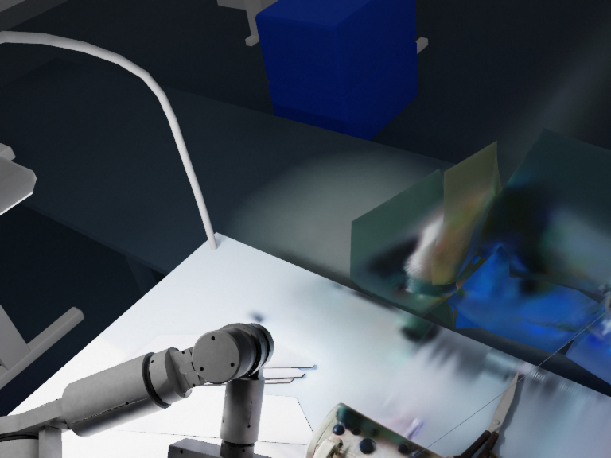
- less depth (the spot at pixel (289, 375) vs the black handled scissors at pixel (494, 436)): The black handled scissors at pixel (494, 436)
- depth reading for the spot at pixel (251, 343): 72 centimetres
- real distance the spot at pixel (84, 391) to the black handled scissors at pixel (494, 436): 54 centimetres
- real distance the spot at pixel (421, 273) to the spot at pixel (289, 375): 35 centimetres
